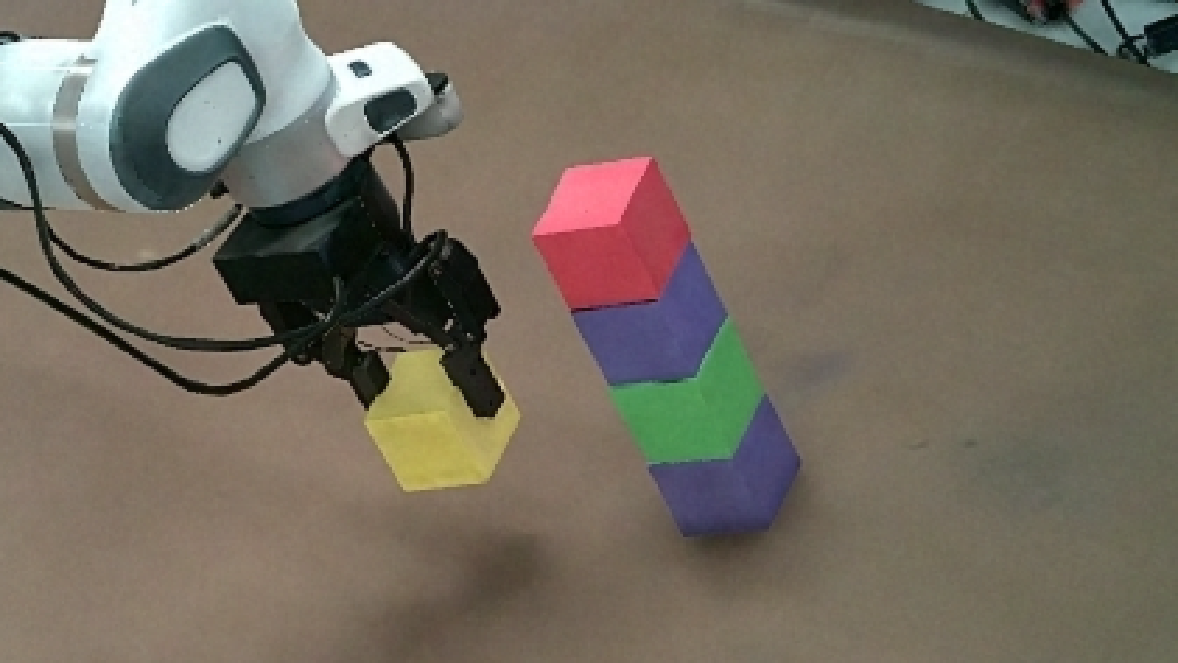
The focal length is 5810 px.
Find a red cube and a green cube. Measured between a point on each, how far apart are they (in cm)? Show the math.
Red cube: at (597, 222), depth: about 331.8 cm
Green cube: at (723, 407), depth: about 339.4 cm
Difference in the image plane: about 13.0 cm
Depth difference = 339.4 - 331.8 = 7.6 cm
Distance = sqrt(difference in the image plane^2 + depth difference^2) = sqrt(13.0^2 + 7.6^2) = 15.1 cm
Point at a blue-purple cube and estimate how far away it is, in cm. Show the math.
Pixel: (717, 510)
Edges: (674, 517), (792, 444)
Size in pixels = sqrt((792 - 674)^2 + (517 - 444)^2) = 139 px
Real size: about 8.3 cm
Distance from the camera = focal length * real size / size in pixels = 5810 * 8.3 / 139 = 346.9 cm
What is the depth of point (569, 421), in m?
3.61
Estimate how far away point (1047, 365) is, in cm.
343.2
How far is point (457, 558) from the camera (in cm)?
355.1
